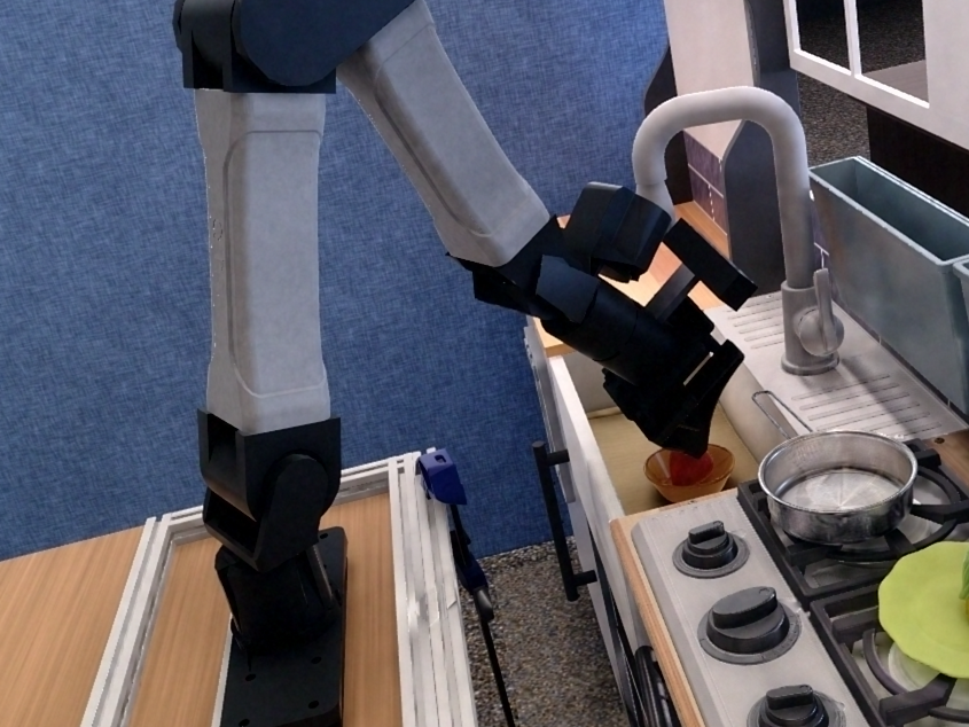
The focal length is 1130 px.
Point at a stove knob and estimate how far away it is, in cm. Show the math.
Location: (735, 614)
Edge pixels: (708, 638), (783, 608)
Apparent span = sqrt((783 - 708)^2 + (638 - 608)^2) = 81 px
Real span: about 4.6 cm
Distance = focal length * real span / apparent span = 1130 * 4.6 / 81 = 64.2 cm
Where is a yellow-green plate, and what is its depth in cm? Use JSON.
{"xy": [919, 578], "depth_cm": 62.9}
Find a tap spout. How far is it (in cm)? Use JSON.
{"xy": [792, 236], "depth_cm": 91.9}
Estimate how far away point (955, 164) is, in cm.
108.2
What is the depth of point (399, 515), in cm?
83.1
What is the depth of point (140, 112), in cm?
136.4
